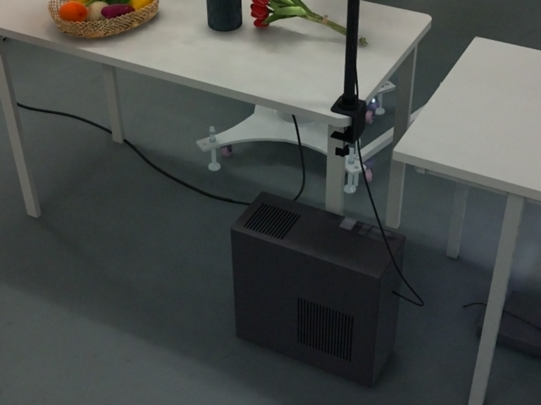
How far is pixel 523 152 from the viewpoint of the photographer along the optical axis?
199.5cm

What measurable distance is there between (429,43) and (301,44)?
1683 mm

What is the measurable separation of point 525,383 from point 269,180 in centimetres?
116.4

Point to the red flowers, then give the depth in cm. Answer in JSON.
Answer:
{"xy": [284, 11], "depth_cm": 235.6}

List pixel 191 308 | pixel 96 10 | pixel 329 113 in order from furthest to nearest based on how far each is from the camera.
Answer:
pixel 191 308, pixel 96 10, pixel 329 113

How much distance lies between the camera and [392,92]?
3.629m

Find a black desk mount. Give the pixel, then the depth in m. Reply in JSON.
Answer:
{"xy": [341, 108], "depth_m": 2.131}

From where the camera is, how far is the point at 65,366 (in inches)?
98.75

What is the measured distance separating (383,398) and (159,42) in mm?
1130

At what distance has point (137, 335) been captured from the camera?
259.9cm

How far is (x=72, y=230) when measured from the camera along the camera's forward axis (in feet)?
9.747

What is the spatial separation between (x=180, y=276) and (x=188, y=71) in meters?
0.755

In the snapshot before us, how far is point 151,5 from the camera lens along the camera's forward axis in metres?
2.468

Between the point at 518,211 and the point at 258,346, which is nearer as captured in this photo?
the point at 518,211

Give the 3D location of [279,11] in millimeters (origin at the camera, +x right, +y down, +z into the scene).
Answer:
(23, -499, 2343)

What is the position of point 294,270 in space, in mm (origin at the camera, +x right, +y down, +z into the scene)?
(60, 173, 2292)

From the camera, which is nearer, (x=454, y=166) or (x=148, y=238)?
(x=454, y=166)

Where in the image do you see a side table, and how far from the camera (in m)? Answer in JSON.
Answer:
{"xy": [495, 131], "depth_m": 2.062}

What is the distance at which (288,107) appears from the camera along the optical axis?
217.1 centimetres

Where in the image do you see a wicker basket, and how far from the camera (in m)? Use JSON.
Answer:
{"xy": [146, 13], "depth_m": 2.470}

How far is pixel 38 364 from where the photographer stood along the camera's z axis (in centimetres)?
251.6

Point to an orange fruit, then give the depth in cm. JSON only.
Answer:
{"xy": [69, 10], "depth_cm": 236.7}

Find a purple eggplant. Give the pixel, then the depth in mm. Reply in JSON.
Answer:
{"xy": [113, 10], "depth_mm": 2386}
